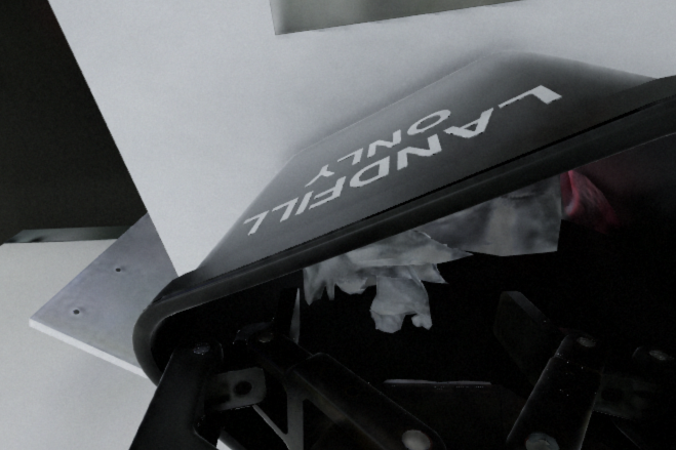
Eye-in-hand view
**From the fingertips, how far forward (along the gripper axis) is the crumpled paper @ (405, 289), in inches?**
0.7

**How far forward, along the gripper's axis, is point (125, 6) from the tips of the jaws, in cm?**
9.7

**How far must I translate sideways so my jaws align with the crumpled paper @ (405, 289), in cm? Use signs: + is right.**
+1.0

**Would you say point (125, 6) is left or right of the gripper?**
left

